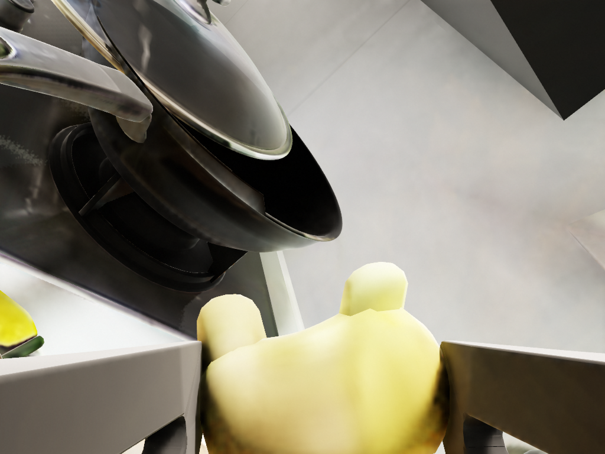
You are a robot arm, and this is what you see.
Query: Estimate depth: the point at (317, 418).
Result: 78 mm
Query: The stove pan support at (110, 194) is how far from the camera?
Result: 464 mm
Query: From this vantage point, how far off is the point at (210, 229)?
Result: 432 mm
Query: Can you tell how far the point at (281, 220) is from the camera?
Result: 592 mm
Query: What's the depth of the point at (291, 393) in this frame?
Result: 79 mm
